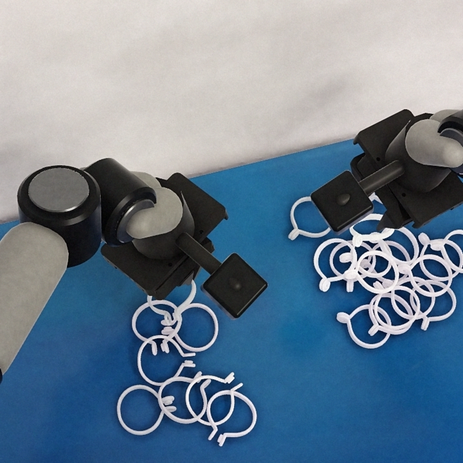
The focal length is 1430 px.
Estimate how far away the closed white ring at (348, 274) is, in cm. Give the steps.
Physical size ≈ 4.3 cm
Opposite edges: (358, 261), (397, 282)
Size in the image = √((397 - 358)² + (282 - 261)²) = 44 px
Depth = focal length · physical size / size in the image = 1430 · 4.3 / 44 = 139.8 cm
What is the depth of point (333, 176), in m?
1.463
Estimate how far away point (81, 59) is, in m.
1.191
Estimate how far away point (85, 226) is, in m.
1.097
